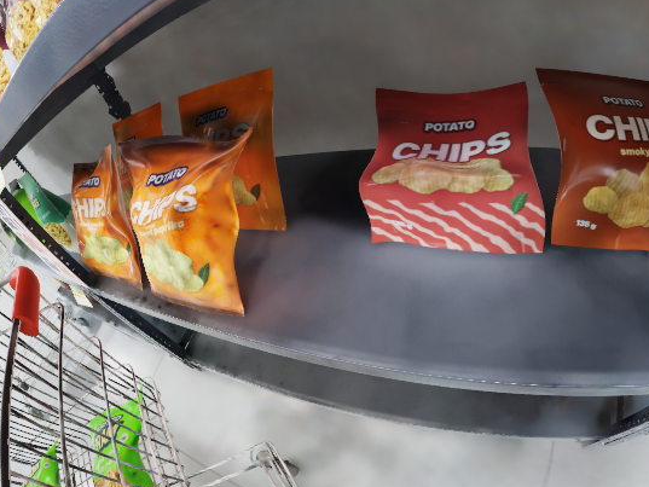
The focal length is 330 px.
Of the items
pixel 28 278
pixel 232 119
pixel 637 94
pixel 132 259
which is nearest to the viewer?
pixel 28 278

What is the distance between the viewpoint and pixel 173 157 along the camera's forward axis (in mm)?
414

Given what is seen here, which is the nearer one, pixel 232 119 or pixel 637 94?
pixel 637 94

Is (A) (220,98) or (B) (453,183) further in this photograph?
(A) (220,98)

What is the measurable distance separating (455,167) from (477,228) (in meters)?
0.079

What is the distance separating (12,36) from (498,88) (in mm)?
697

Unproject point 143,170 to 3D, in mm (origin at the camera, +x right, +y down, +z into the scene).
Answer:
(-261, -104, 418)

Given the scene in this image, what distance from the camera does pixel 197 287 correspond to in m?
0.398

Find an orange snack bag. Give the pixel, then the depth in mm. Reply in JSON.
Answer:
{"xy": [183, 230], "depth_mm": 376}

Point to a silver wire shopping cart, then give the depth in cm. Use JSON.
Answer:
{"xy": [32, 309], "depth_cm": 18.9}

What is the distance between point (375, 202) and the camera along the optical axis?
38.7cm

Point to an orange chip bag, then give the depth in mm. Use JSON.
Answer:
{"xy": [91, 185], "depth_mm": 497}

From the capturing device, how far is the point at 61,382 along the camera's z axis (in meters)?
0.188

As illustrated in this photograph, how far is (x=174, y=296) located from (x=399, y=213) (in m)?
0.337

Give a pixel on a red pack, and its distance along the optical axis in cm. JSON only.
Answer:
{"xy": [413, 173], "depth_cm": 34.1}

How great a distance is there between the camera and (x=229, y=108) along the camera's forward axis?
0.469 m

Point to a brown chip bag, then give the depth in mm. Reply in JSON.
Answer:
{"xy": [626, 154], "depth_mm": 235}

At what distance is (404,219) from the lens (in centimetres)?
38.9

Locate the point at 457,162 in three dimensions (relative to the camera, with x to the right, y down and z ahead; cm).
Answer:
(15.1, -9.1, 34.6)

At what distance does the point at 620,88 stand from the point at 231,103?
0.567 meters

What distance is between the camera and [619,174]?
0.787 ft

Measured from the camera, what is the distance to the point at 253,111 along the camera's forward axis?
0.457 metres
